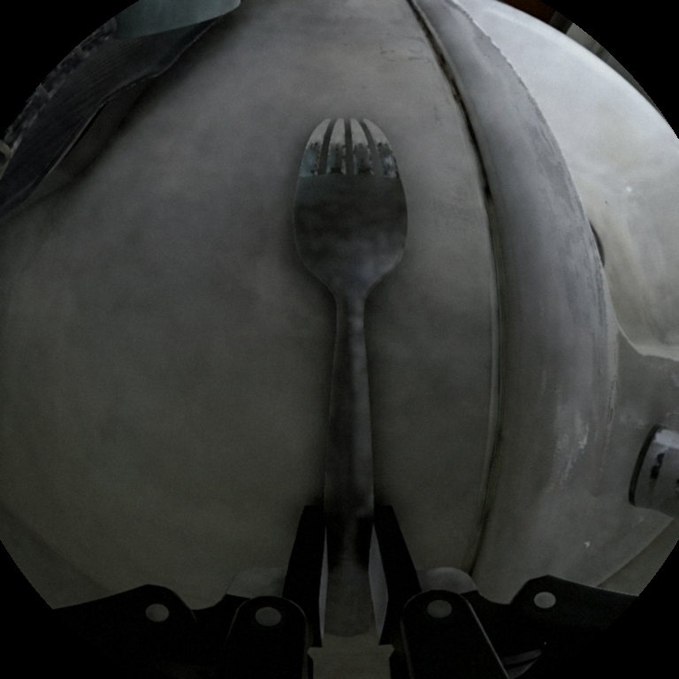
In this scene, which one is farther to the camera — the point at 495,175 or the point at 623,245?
the point at 623,245

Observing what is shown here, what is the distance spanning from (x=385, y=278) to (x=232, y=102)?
0.109 meters

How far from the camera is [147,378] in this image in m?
0.074

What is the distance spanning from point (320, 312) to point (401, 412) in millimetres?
36

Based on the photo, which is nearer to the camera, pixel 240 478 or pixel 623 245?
pixel 240 478

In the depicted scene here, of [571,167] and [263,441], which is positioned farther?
[571,167]

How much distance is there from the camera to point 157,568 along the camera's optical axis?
6.8 cm

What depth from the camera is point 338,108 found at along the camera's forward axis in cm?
8.1

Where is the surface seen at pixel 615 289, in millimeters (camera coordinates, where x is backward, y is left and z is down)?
(-270, -446, -81)

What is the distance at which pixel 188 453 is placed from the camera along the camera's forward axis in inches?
2.84

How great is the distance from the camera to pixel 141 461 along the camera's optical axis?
7.2cm

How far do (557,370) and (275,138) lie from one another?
0.121 meters

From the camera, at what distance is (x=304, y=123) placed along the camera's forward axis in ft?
0.265

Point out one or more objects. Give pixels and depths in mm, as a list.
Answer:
- fork [331, 212]: 55 mm

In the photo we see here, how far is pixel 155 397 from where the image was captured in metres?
0.073

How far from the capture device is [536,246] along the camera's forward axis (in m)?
0.064

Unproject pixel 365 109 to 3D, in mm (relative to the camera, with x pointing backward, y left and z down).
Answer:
(-81, -10, -93)

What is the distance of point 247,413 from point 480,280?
3.19 inches
